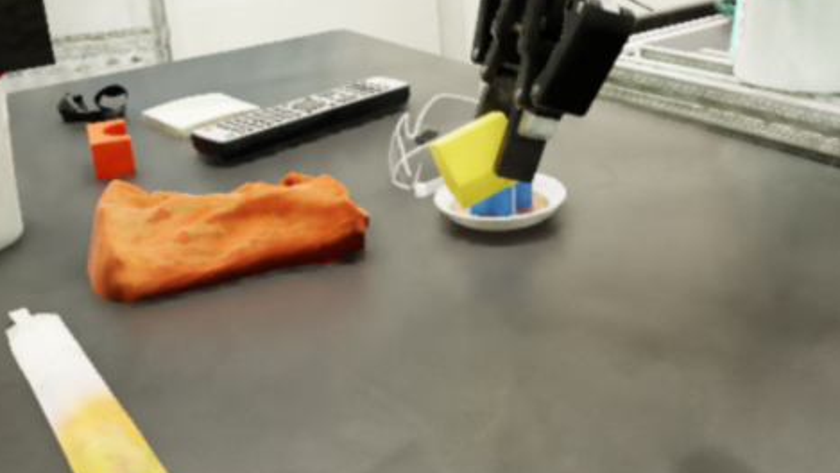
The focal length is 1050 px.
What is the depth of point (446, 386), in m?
0.497
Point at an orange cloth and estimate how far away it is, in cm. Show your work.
Location: (163, 248)
Edges: (91, 243), (365, 231)
Span in the image = sqrt((365 - 91)**2 + (243 - 231)**2) = 274 px
Real span ~ 16.3 cm
Depth = focal length * real span / span in the image = 1050 * 16.3 / 274 = 62.5 cm
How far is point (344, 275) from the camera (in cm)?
62.0
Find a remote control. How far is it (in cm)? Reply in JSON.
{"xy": [337, 104], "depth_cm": 89.4}
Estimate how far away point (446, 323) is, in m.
0.556
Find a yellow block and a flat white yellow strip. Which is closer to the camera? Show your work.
Yellow block: pixel (473, 153), depth ~ 53.8 cm
Flat white yellow strip: pixel (76, 416), depth ~ 48.0 cm
Depths: 48.0 < 53.8
Closer: flat white yellow strip
